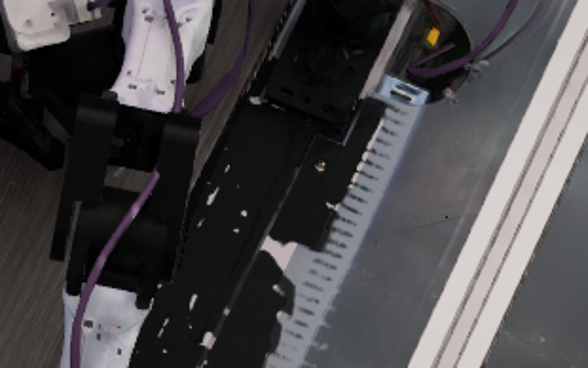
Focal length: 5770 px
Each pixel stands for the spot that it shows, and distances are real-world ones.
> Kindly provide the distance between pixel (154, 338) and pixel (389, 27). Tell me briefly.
About 0.33 m.
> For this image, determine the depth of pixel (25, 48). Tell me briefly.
Close to 4.20 m.
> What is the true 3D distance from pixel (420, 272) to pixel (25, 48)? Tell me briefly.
~0.48 m
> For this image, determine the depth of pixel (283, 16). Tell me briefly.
Close to 4.64 m.
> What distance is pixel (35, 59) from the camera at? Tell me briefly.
4.40 m from the camera.
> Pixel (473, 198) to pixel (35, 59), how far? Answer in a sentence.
It's about 0.39 m.
